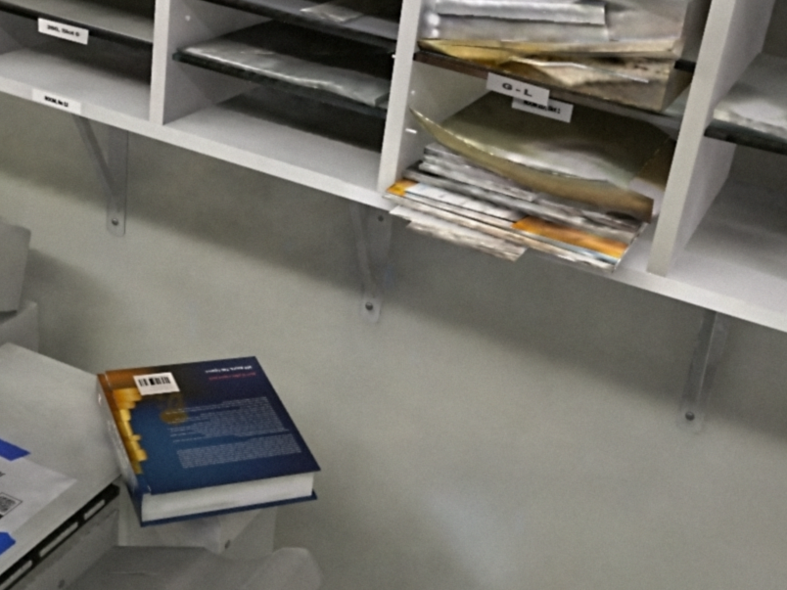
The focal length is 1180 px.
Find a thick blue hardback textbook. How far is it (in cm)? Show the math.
Location: (165, 437)
Edges: (113, 450), (293, 422)
Size in pixels = sqrt((293 - 113)^2 + (450 - 422)^2) = 182 px
Real size: about 19.9 cm
Distance = focal length * real size / size in pixels = 1180 * 19.9 / 182 = 129.0 cm
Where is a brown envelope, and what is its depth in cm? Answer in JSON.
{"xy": [644, 190], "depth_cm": 105.4}
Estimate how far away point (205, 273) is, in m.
1.568
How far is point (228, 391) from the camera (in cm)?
137.9
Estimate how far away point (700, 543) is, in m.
1.397
